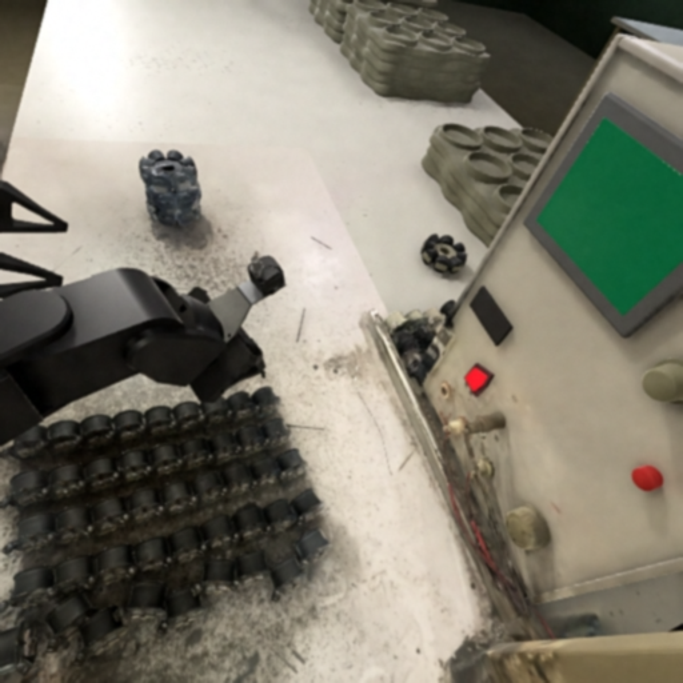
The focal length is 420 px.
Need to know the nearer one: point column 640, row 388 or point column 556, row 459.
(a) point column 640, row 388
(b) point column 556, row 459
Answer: (a)
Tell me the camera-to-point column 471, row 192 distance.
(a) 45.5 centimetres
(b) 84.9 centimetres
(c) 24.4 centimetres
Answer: (b)
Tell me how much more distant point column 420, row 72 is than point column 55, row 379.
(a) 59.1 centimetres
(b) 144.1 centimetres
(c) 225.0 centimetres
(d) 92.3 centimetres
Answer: (d)
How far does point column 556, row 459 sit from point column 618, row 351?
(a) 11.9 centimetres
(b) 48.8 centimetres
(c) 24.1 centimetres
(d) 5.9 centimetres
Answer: (a)
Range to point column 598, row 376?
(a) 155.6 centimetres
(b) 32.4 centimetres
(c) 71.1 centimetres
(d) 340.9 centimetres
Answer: (b)
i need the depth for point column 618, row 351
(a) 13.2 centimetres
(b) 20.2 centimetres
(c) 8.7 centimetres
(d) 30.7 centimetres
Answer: (d)
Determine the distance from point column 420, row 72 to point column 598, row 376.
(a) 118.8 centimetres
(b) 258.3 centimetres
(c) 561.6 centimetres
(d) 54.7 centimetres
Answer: (a)
